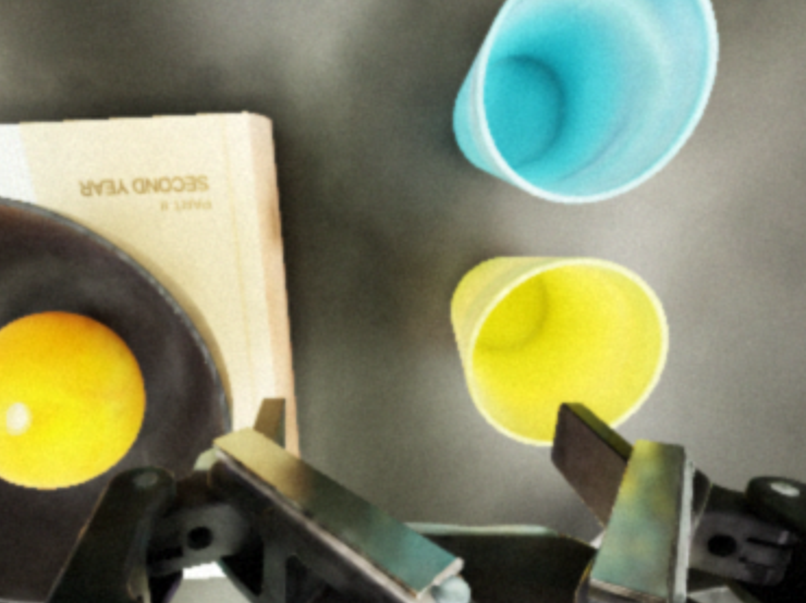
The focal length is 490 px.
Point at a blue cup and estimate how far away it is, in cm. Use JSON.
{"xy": [639, 88], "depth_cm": 19.0}
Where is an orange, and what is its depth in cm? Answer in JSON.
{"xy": [33, 412], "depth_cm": 18.6}
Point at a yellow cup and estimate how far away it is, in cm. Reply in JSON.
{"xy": [547, 334], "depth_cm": 26.6}
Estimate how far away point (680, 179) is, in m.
0.252
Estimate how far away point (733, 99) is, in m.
0.240
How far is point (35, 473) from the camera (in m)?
0.193
